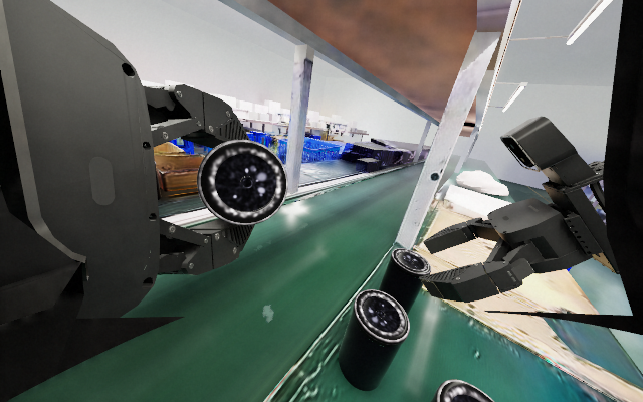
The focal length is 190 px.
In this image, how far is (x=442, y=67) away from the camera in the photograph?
64.5 cm

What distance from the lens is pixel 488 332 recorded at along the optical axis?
33.0cm

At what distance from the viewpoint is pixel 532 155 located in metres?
0.19

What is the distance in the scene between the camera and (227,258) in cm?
14.0

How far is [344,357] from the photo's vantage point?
0.769 feet

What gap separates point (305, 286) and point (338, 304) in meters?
0.07

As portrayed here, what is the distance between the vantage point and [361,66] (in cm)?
79.1

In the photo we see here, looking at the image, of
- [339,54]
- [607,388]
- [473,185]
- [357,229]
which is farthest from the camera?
[473,185]

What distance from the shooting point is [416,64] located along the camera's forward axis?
0.66 m

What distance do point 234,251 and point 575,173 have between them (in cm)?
32.3

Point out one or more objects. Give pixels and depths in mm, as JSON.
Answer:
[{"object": "white bag", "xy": [483, 184], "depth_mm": 1294}]

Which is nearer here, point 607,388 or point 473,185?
point 607,388

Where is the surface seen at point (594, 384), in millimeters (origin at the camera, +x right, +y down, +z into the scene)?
(396, 266, 276)

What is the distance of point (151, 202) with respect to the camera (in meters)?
0.07

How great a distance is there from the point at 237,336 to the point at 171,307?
113mm

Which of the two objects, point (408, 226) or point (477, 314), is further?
point (408, 226)

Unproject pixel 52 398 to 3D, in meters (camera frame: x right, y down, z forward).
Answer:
(-0.260, 0.191, 0.184)

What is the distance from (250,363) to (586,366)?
512 mm
